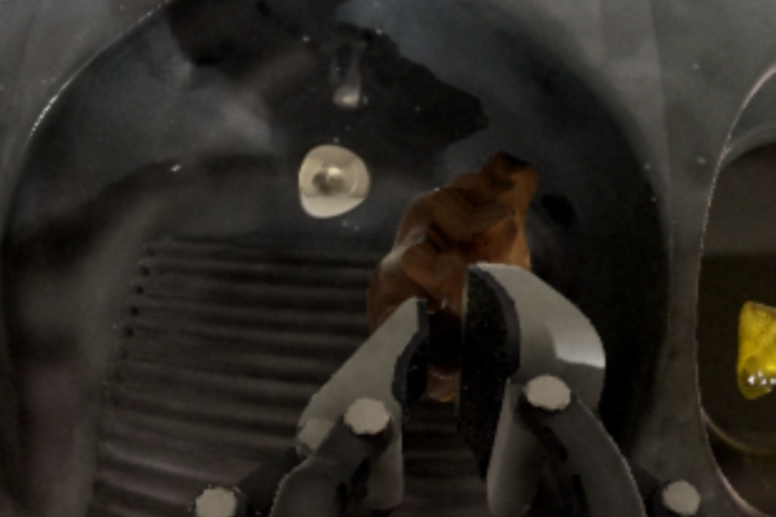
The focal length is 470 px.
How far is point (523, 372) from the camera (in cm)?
8.2
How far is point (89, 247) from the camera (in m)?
0.326
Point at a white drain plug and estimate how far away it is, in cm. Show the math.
Location: (345, 179)
Endpoints: (298, 176), (373, 176)
Span in pixels = 373 - 298 = 75 px
Real span ≈ 6.5 cm
Depth = focal length × real span / span in pixels = 470 × 6.5 / 75 = 40.7 cm
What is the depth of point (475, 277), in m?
0.096
